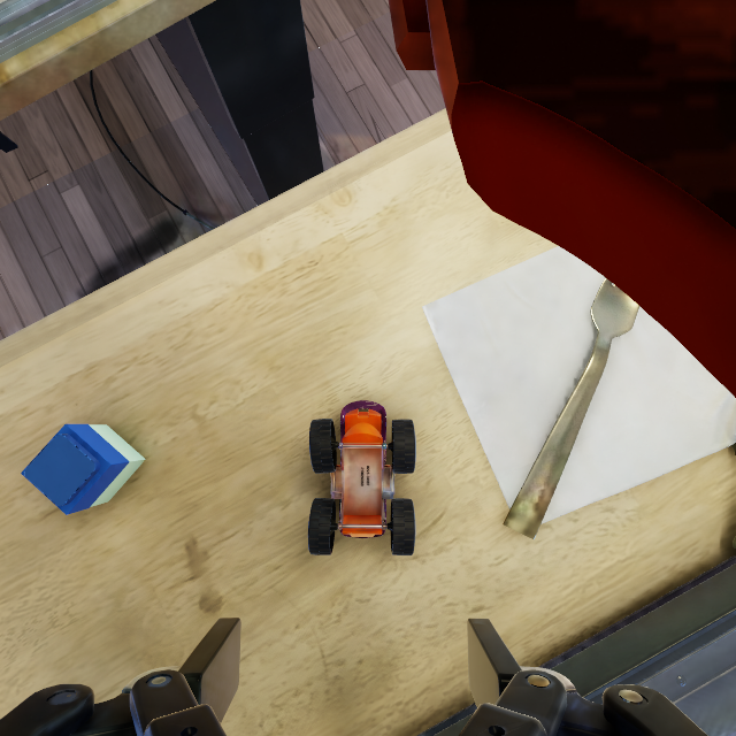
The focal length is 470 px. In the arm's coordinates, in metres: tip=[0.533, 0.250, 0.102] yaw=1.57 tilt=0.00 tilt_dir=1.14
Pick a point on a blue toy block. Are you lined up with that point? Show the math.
Blue toy block: pixel (63, 460)
Where the gripper would land: (359, 552)
Gap right in the image ~ -0.146 m
Gap up in the image ~ 0.054 m
Image right, in the arm's axes = (cos(yaw), sin(yaw)) = (cos(1.57), sin(1.57)) = (0.001, 1.000)
Image up, in the arm's axes = (-sin(yaw), cos(yaw)) = (-1.000, 0.001)
Move = gap right * image right + gap up * image up = -0.146 * (0.001, 1.000) + 0.054 * (-1.000, 0.001) = (-0.054, -0.146) m
Goal = tip + move = (0.533, 0.250) + (-0.054, -0.146) = (0.479, 0.104) m
Length of the move = sqrt((-0.054)**2 + (-0.146)**2) = 0.156 m
Lined up (within 0.02 m)? 0.156 >= 0.02, so no
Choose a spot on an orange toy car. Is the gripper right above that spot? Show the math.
Orange toy car: pixel (361, 516)
Where the gripper would land: (359, 552)
Gap right in the image ~ 0.001 m
Gap up in the image ~ 0.023 m
Image right, in the arm's axes = (cos(yaw), sin(yaw)) = (cos(1.57), sin(1.57)) = (0.001, 1.000)
Image up, in the arm's axes = (-sin(yaw), cos(yaw)) = (-1.000, 0.001)
Move = gap right * image right + gap up * image up = 0.001 * (0.001, 1.000) + 0.023 * (-1.000, 0.001) = (-0.023, 0.001) m
Goal = tip + move = (0.533, 0.250) + (-0.023, 0.001) = (0.510, 0.251) m
Length of the move = sqrt((-0.023)**2 + 0.001**2) = 0.023 m
Lined up (within 0.02 m)? 0.023 >= 0.02, so no
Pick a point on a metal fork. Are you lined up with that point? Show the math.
Metal fork: pixel (524, 519)
Where the gripper would land: (359, 552)
Gap right in the image ~ 0.094 m
Gap up in the image ~ 0.019 m
Image right, in the arm's axes = (cos(yaw), sin(yaw)) = (cos(1.57), sin(1.57)) = (0.001, 1.000)
Image up, in the arm's axes = (-sin(yaw), cos(yaw)) = (-1.000, 0.001)
Move = gap right * image right + gap up * image up = 0.094 * (0.001, 1.000) + 0.019 * (-1.000, 0.001) = (-0.019, 0.094) m
Goal = tip + move = (0.533, 0.250) + (-0.019, 0.094) = (0.514, 0.344) m
Length of the move = sqrt((-0.019)**2 + 0.094**2) = 0.096 m
Lined up (within 0.02 m)? 0.096 >= 0.02, so no
